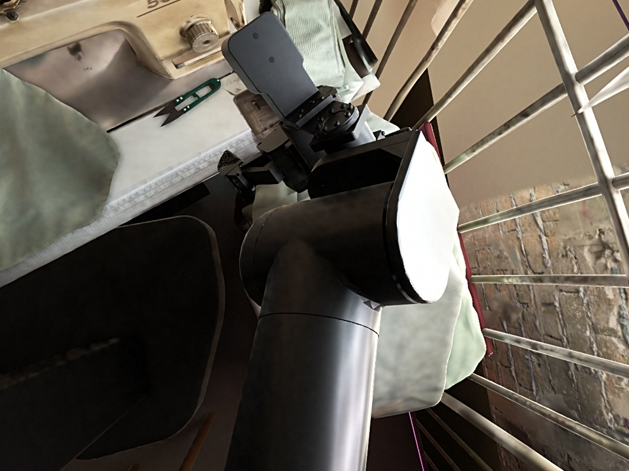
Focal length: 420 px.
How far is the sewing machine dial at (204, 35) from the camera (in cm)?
63.0
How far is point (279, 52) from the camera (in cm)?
33.5
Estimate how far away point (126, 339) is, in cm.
105.1
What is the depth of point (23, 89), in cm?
68.9
